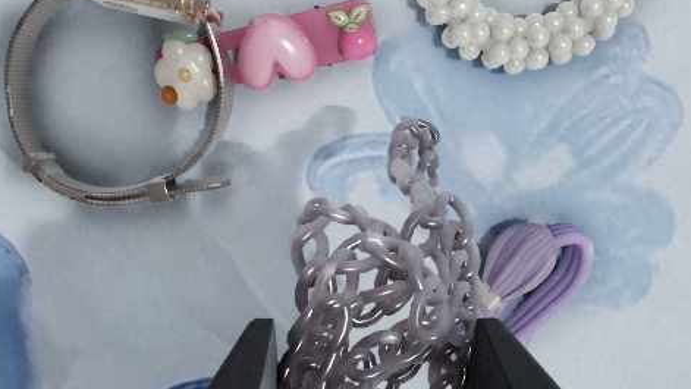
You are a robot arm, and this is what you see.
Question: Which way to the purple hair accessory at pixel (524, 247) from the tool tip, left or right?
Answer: right

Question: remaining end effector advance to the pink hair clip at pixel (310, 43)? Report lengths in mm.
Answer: 111

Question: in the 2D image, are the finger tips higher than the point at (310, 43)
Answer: no

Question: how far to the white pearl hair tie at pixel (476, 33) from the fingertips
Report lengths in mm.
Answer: 108

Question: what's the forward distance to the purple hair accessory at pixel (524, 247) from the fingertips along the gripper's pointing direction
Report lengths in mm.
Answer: 84

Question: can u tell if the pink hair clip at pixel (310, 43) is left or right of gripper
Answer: left

